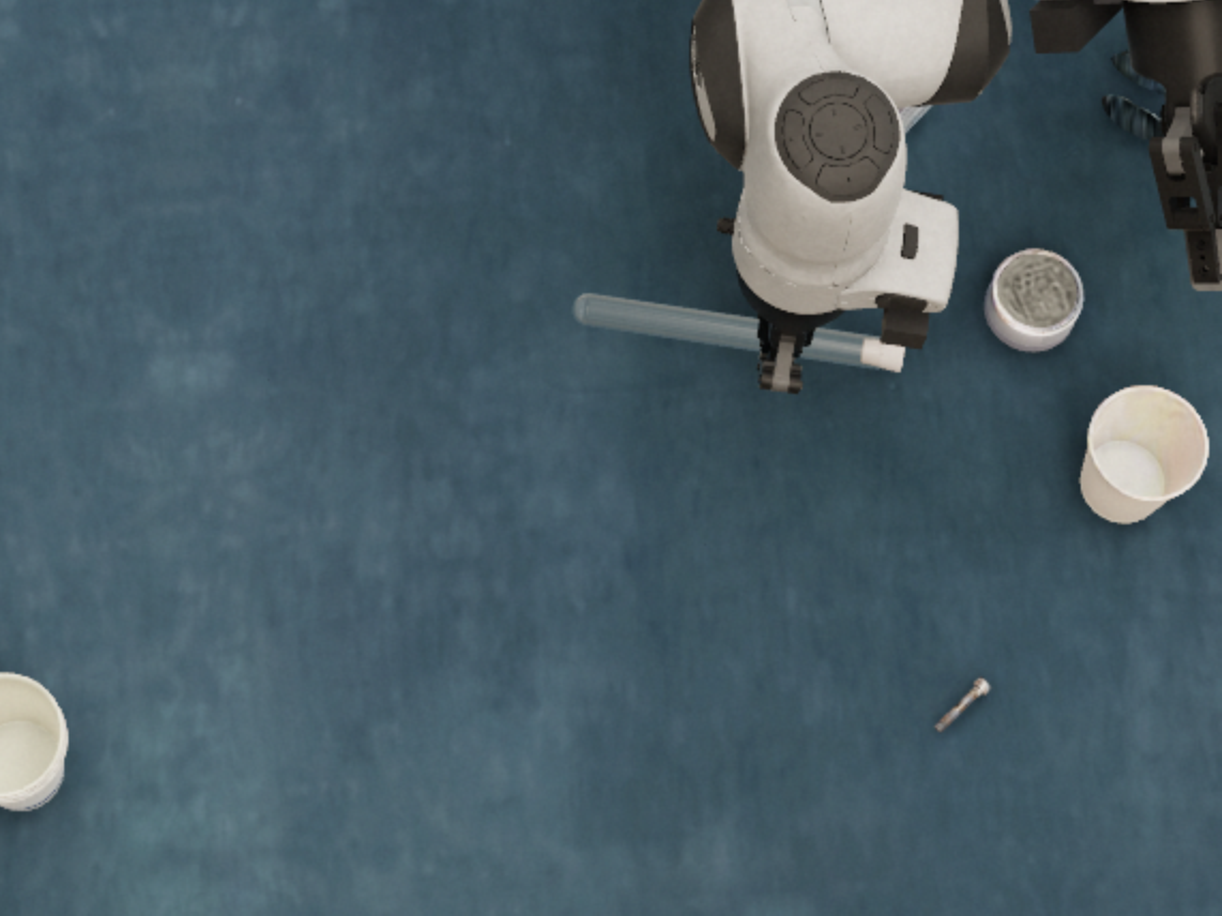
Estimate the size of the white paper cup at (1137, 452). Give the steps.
Real span ≈ 7.3 cm
Edges: (1104, 401), (1168, 498)
Span in the image = sqrt((1168 - 1104)^2 + (498 - 401)^2) = 116 px
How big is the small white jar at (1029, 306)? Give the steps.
Real span ≈ 6.3 cm
Edges: (1013, 339), (1055, 255)
Span in the image = sqrt((1055 - 1013)^2 + (339 - 255)^2) = 94 px
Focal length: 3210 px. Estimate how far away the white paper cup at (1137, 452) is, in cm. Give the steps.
Depth = focal length * real span / span in the image = 3210 * 7.3 / 116 = 202.0 cm
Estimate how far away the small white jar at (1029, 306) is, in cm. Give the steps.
Depth = focal length * real span / span in the image = 3210 * 6.3 / 94 = 215.1 cm
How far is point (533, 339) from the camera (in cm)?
209.8
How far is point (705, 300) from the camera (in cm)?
211.0
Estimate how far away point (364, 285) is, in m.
2.109
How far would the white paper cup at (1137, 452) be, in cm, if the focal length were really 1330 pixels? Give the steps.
Depth = focal length * real span / span in the image = 1330 * 7.3 / 116 = 83.7 cm
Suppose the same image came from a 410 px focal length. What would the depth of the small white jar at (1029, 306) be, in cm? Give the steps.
Depth = focal length * real span / span in the image = 410 * 6.3 / 94 = 27.5 cm
